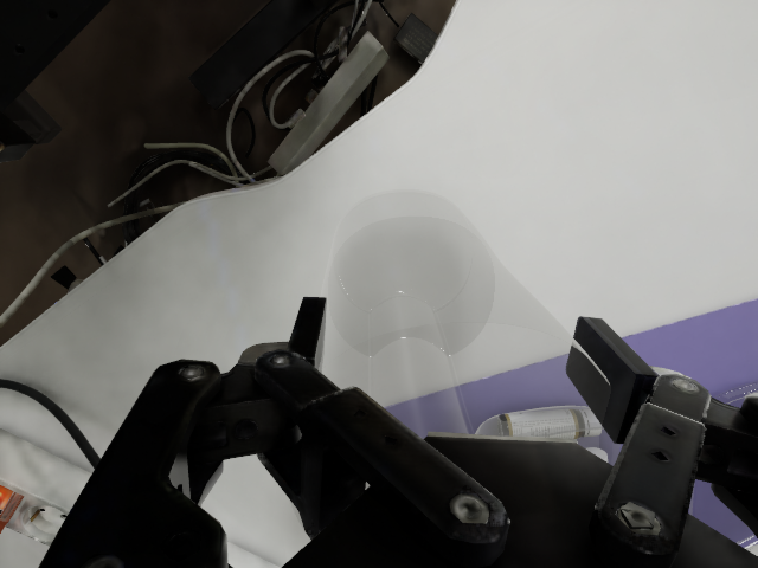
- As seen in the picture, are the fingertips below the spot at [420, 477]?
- No
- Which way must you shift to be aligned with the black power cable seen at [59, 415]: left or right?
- Left
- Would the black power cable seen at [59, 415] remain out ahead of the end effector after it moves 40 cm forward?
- No
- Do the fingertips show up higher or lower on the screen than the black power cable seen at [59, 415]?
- Higher
